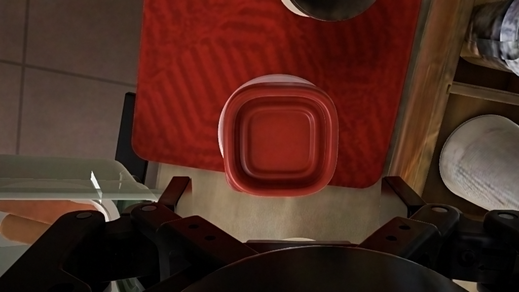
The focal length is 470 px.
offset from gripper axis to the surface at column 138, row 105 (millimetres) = left 98, then up 15
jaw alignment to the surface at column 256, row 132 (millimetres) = left 13, then up 10
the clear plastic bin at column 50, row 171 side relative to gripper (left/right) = left
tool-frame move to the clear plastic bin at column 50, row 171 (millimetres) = left 163, then down 32, then forward 132
